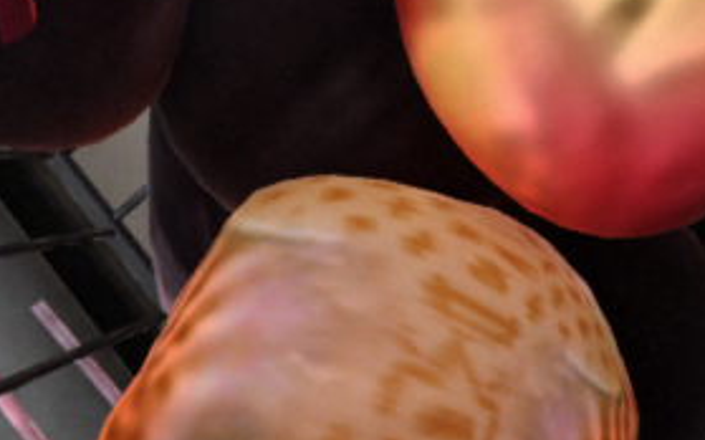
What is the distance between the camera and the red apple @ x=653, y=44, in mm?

Approximately 181mm.

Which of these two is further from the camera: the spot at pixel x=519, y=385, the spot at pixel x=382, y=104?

Farther: the spot at pixel x=382, y=104

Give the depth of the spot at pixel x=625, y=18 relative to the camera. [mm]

180mm or so.

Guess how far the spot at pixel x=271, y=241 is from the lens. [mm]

Its depth is about 182mm.

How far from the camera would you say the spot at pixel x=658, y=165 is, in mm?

Estimated at 188mm.

